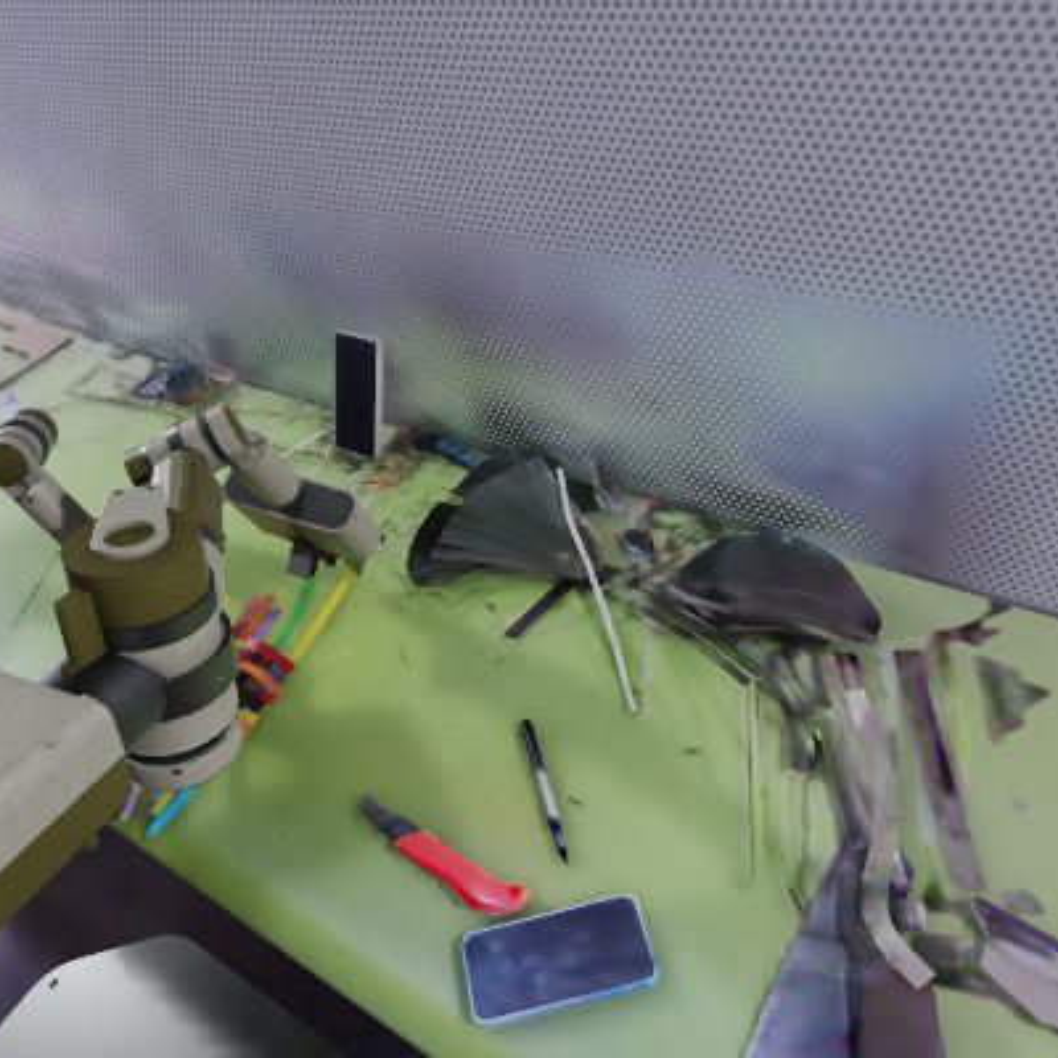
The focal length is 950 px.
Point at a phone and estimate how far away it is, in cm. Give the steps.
Pixel: (604, 935)
Opposite edges: (468, 983), (647, 937)
Size in the image = √((647 - 468)² + (983 - 937)²) = 185 px
Real size ≈ 15.0 cm
Distance from the camera = focal length · real size / size in the image = 950 · 15.0 / 185 = 77.0 cm
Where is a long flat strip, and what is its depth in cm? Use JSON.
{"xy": [948, 813], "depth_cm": 81.0}
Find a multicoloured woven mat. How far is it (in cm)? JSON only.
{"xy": [263, 694], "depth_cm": 103.8}
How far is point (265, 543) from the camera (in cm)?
121.7
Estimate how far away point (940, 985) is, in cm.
72.2
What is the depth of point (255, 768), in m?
0.97
